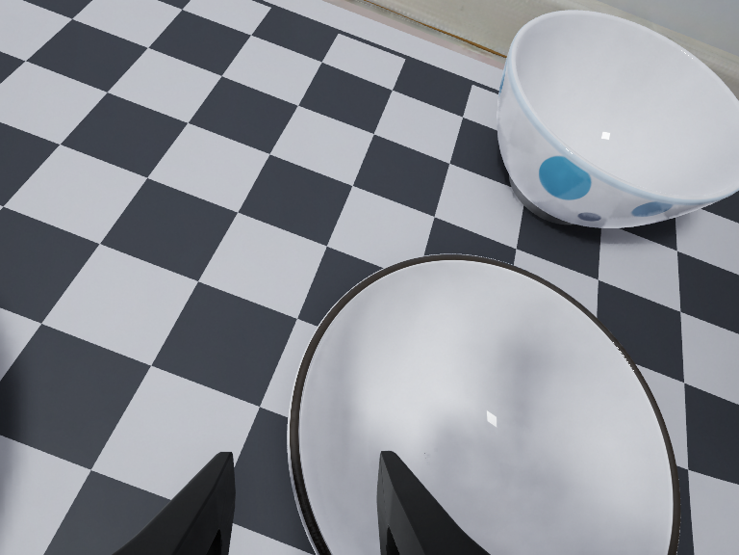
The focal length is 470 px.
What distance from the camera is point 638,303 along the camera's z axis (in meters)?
0.24

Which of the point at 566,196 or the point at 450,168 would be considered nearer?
the point at 566,196

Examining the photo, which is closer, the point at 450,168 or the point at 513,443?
the point at 513,443

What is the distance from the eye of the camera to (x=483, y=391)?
0.18 metres

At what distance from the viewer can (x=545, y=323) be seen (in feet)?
0.55

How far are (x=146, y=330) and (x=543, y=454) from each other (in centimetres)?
15.6

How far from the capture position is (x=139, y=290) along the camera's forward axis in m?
0.19

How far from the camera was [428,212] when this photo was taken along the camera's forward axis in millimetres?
241

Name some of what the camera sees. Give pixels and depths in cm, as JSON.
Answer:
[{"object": "white bowl", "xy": [618, 96], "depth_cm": 26.2}]

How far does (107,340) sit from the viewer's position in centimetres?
17.6

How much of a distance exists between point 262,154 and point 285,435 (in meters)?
0.14

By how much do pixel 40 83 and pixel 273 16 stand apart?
13.6cm

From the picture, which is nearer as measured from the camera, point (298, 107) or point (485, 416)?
point (485, 416)

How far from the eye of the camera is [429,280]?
0.531 ft

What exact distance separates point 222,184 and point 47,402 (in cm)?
11.6

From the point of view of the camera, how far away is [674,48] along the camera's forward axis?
24.1cm

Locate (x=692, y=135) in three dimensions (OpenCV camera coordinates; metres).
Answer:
(0.160, -0.071, 0.243)

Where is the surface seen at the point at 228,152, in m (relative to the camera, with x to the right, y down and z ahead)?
(-0.071, -0.062, 0.231)
